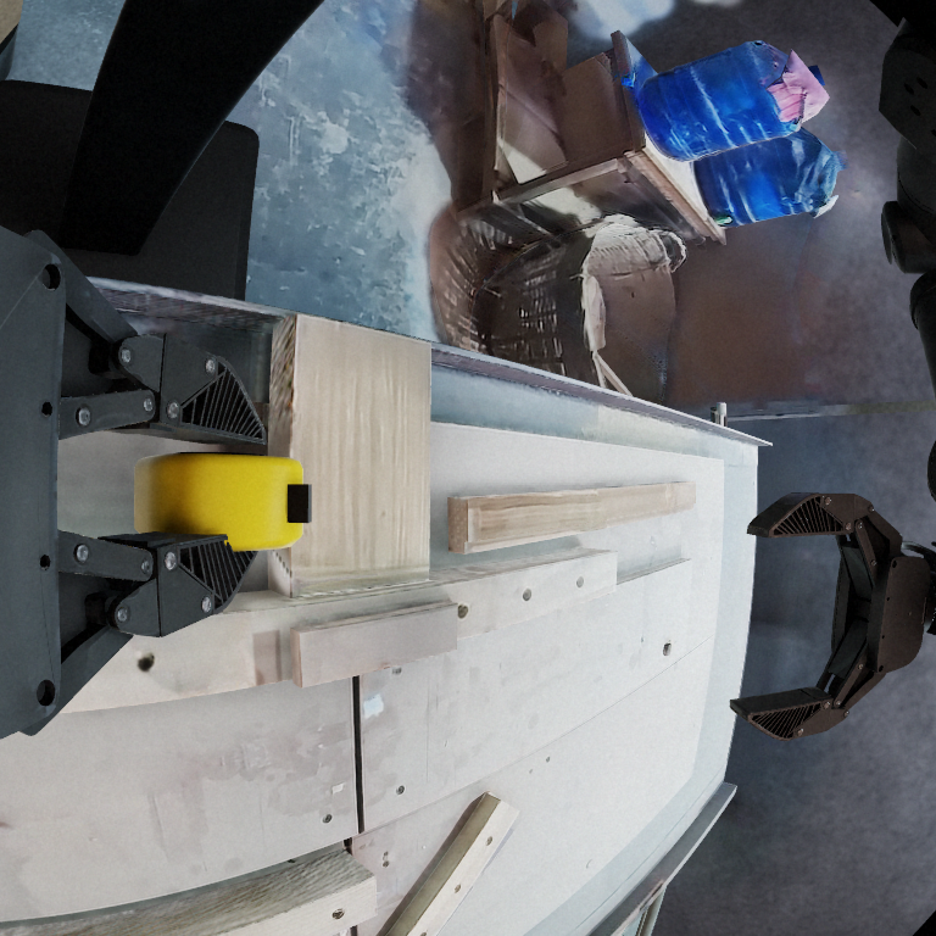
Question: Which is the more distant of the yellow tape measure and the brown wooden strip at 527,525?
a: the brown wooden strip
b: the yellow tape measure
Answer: a

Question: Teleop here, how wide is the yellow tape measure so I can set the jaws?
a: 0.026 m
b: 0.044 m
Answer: a

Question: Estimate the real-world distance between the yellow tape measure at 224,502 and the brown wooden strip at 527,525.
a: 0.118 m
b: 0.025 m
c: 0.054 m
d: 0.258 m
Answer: d

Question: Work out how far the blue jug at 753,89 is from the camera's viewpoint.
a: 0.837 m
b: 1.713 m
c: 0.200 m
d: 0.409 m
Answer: a

